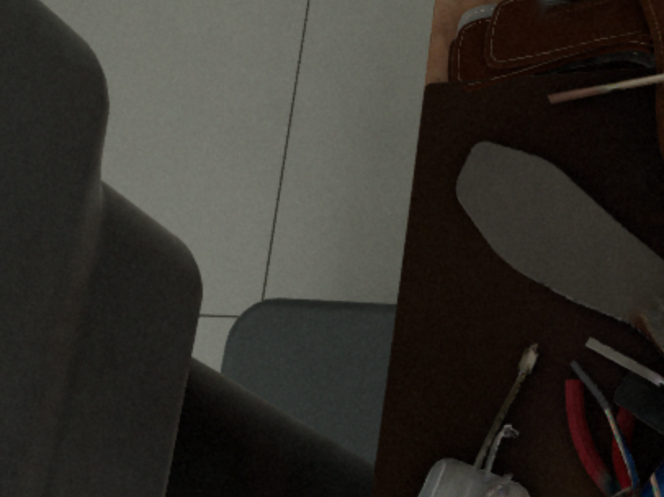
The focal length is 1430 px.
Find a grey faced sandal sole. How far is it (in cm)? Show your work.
Location: (617, 286)
Edges: (585, 306), (642, 242)
Size in pixels = √((642 − 585)² + (306 − 242)²) = 86 px
Real size ≈ 5.4 cm
Depth = focal length × real size ÷ size in pixels = 1430 × 5.4 ÷ 86 = 89.8 cm
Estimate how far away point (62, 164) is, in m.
0.619
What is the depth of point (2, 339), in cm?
57.6
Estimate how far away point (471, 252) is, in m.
0.930
